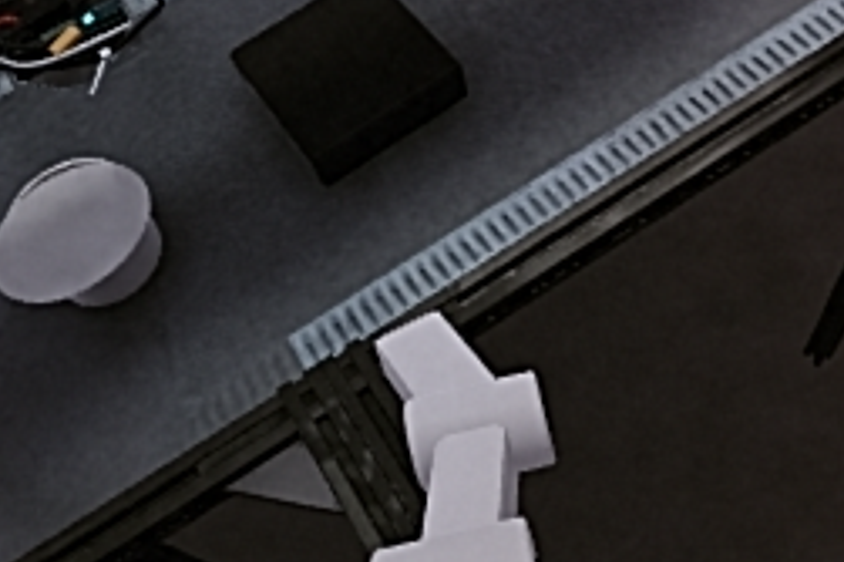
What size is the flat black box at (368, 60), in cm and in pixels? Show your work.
Actual size ≈ 12.6 cm
Edge pixels: (275, 122), (423, 24)
Apparent size = √((423 − 275)² + (122 − 24)²) = 178 px
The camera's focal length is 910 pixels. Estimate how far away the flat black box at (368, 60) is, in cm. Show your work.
Distance from the camera = focal length × actual size ÷ apparent size = 910 × 12.6 ÷ 178 = 64.4 cm
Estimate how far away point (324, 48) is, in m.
0.647
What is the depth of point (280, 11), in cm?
72.1
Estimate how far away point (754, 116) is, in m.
0.603
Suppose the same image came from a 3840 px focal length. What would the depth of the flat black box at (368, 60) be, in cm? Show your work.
Distance from the camera = focal length × actual size ÷ apparent size = 3840 × 12.6 ÷ 178 = 271.8 cm
